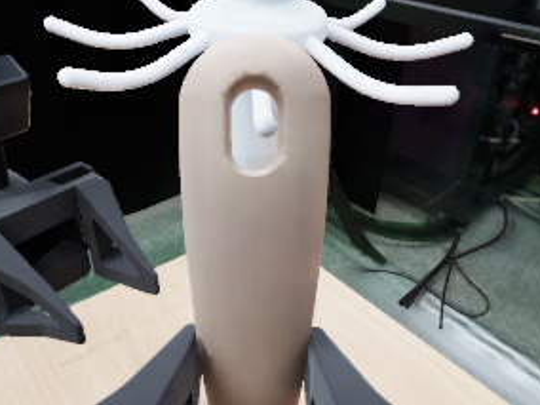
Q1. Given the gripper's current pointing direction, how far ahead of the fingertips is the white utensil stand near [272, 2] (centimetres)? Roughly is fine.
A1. 5 cm.

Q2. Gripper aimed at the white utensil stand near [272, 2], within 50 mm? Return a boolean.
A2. False

